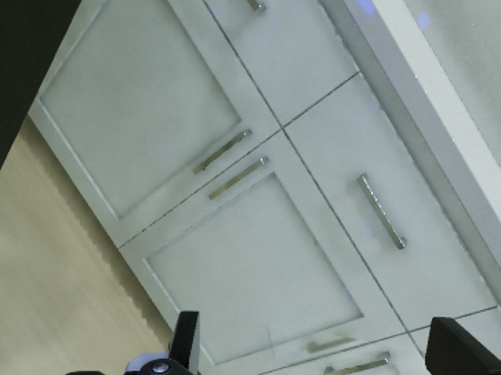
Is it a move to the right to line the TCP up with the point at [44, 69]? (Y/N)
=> N
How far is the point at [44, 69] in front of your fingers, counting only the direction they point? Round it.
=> approx. 21 centimeters
